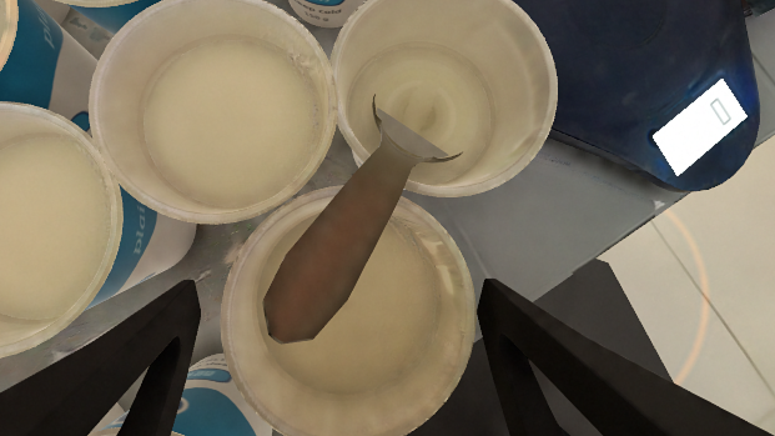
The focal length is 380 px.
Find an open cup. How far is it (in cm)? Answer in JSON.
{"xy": [176, 103], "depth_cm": 13.2}
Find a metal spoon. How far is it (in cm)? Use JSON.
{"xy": [328, 261], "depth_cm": 6.1}
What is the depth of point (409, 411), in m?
0.105
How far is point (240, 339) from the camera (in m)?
0.108
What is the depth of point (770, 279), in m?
0.983
